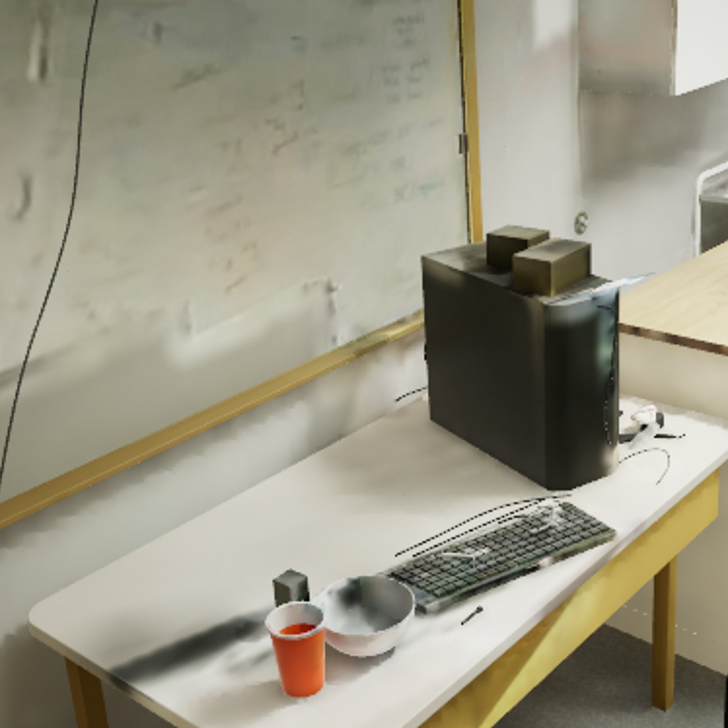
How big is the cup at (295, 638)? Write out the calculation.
Real size ~ 14.5 cm
Opposite edges: (295, 601), (295, 696)
Size in pixels = 696 - 601 = 95 px
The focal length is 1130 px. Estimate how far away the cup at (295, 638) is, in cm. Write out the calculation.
Depth = focal length * real size / size in pixels = 1130 * 14.5 / 95 = 172.5 cm
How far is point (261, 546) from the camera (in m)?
2.214
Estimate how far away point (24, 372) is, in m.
2.004
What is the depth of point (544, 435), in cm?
231.5
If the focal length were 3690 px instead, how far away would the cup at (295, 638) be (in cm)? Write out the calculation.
Depth = focal length * real size / size in pixels = 3690 * 14.5 / 95 = 563.2 cm
